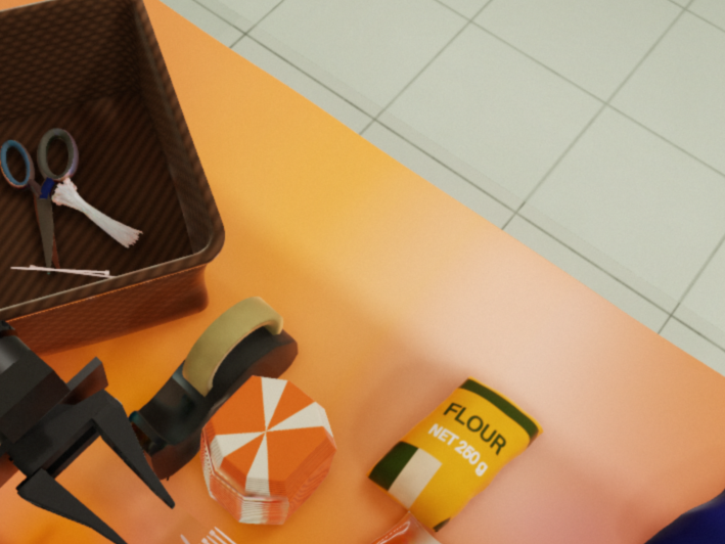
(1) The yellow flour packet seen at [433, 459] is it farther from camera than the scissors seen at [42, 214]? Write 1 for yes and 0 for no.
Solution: 0
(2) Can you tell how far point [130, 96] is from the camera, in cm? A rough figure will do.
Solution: 96
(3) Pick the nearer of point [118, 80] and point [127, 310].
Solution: point [127, 310]
